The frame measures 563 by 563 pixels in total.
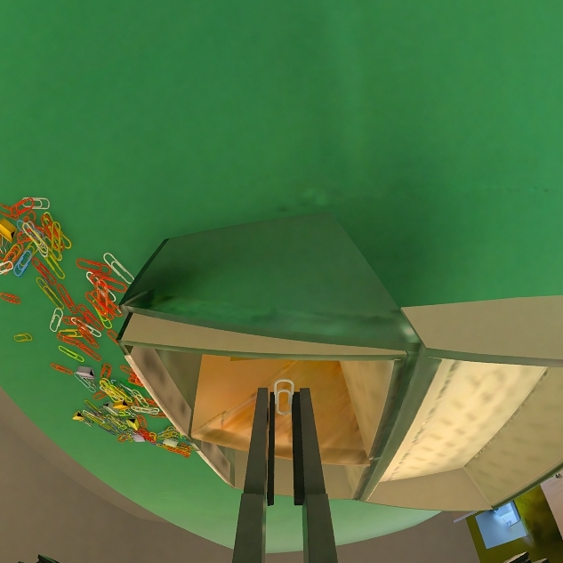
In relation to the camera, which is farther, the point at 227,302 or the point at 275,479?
the point at 275,479

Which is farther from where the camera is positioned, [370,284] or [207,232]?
[207,232]

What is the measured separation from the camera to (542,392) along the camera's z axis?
0.093 m

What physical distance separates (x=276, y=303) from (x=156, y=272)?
63mm

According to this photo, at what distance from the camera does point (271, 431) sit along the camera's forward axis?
0.304 ft

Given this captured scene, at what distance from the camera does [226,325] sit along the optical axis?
0.085m

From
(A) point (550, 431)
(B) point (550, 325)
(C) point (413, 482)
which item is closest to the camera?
(B) point (550, 325)

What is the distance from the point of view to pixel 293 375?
16.0 cm

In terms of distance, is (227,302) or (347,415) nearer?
(227,302)

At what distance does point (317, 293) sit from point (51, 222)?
17.1 cm

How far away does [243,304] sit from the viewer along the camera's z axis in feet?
0.299

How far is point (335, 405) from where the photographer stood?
0.138 meters

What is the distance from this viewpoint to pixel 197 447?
0.134 meters

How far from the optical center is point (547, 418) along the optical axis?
88 millimetres

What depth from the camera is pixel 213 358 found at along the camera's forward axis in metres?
0.174

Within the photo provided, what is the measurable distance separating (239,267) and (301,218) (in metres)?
0.057

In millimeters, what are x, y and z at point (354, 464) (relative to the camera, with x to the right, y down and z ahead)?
(34, 85, 109)

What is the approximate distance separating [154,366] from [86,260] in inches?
4.06

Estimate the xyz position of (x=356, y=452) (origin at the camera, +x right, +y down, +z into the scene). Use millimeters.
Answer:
(35, 80, 113)

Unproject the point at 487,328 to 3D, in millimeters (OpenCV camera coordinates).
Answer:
(60, 14, 66)

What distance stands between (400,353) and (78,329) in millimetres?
223

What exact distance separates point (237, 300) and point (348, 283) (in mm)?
38

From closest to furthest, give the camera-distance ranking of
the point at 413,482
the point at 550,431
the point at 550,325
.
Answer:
1. the point at 550,325
2. the point at 550,431
3. the point at 413,482
